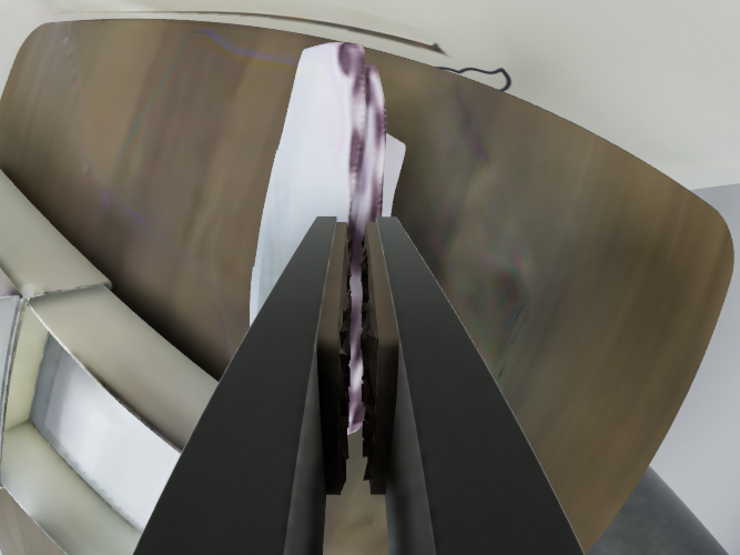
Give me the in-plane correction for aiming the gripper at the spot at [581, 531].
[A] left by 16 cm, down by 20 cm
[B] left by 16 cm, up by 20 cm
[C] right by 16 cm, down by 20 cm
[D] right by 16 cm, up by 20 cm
C
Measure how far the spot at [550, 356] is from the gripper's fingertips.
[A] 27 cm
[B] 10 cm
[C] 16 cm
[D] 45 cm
C
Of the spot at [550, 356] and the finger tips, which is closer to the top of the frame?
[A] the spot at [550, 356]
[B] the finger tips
B
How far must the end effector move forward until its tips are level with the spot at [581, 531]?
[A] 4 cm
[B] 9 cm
A
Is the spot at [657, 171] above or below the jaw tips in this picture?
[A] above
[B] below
A
